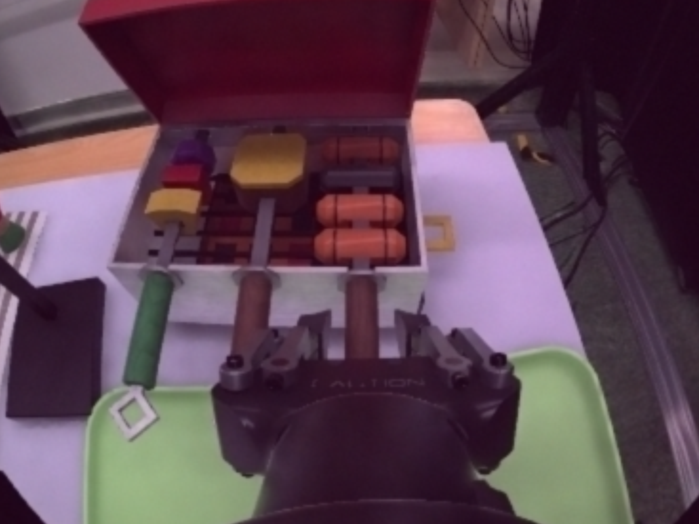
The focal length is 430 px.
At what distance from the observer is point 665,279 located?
3.333ft

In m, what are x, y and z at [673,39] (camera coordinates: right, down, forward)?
(0.889, -0.585, 0.829)

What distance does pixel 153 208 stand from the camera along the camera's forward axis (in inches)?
10.28

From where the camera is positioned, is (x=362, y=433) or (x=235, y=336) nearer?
(x=362, y=433)

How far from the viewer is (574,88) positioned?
114.3cm

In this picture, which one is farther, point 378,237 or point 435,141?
point 435,141

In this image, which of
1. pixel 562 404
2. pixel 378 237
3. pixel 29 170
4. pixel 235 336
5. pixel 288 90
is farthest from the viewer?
pixel 29 170

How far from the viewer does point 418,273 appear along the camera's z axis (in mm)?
244

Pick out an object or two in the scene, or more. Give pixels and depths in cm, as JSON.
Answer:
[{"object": "green-handled utensil", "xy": [139, 374], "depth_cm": 21.1}, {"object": "skewer", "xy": [357, 319], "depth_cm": 22.7}, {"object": "dark sausage", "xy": [362, 176], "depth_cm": 27.8}, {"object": "stand", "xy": [56, 359], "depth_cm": 28.6}]

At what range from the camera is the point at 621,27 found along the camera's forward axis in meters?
1.055

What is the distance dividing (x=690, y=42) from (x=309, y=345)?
120.1cm

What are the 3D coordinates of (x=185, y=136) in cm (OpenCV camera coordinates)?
(-13.0, -9.7, 31.5)

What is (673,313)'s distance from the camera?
3.148ft

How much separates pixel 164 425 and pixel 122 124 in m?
1.404

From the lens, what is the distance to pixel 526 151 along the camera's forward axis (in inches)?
50.27

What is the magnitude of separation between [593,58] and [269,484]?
1579 mm

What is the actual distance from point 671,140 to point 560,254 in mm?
472

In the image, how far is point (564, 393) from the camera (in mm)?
284
